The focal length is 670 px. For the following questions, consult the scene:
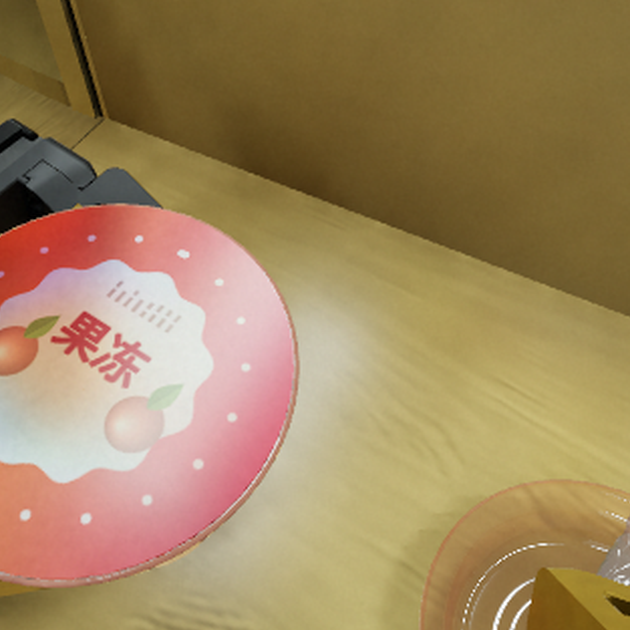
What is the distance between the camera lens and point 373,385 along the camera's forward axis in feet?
0.773

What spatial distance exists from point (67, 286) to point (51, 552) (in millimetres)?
58

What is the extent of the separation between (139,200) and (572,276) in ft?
0.516

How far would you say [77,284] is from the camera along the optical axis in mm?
148

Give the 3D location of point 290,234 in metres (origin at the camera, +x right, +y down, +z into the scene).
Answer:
(-0.011, -0.034, 0.273)

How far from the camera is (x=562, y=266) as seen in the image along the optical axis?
25.0 centimetres

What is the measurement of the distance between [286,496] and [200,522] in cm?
9.3

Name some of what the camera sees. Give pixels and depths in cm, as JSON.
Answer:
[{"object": "pink jelly cup", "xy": [75, 351], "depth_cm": 13.9}]

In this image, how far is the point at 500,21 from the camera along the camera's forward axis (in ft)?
0.621

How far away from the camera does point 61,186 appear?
182 millimetres

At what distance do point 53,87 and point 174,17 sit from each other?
0.336ft

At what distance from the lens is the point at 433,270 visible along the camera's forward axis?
0.866 ft

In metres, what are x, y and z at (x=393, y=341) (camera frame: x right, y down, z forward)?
(0.027, 0.009, 0.246)

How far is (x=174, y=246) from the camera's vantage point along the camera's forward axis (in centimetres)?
15.5

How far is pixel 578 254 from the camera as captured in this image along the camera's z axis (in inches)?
9.54
